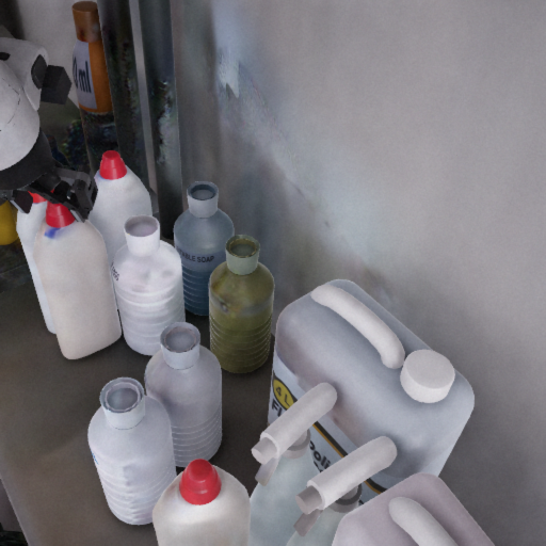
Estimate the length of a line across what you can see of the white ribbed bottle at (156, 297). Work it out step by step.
Physical span ≈ 8.9 cm
Opposite edges: (117, 302), (183, 294)
Apparent span = √((183 - 117)² + (302 - 294)²) = 66 px
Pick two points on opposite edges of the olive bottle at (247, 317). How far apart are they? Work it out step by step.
Physical span ≈ 8.4 cm
Opposite edges: (209, 316), (271, 318)
Apparent span = √((271 - 209)² + (318 - 316)²) = 62 px
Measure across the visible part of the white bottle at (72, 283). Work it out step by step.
Physical span ≈ 8.5 cm
Opposite edges: (44, 292), (110, 272)
Apparent span = √((110 - 44)² + (292 - 272)²) = 69 px
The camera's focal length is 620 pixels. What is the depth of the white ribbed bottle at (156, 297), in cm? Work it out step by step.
Distance from the camera = focal length × physical span / apparent span = 620 × 8.9 / 66 = 83.6 cm
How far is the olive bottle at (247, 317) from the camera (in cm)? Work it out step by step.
Distance from the camera = focal length × physical span / apparent span = 620 × 8.4 / 62 = 84.0 cm
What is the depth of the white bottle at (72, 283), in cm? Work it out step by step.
Distance from the camera = focal length × physical span / apparent span = 620 × 8.5 / 69 = 76.4 cm
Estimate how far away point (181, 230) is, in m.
0.855
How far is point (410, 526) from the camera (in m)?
0.456
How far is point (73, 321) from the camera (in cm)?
82.9
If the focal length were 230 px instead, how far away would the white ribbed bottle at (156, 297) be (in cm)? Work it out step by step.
Distance from the camera = focal length × physical span / apparent span = 230 × 8.9 / 66 = 31.0 cm
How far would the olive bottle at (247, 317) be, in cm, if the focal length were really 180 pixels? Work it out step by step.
Distance from the camera = focal length × physical span / apparent span = 180 × 8.4 / 62 = 24.4 cm
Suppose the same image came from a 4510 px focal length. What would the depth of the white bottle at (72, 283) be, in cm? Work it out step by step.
Distance from the camera = focal length × physical span / apparent span = 4510 × 8.5 / 69 = 555.6 cm
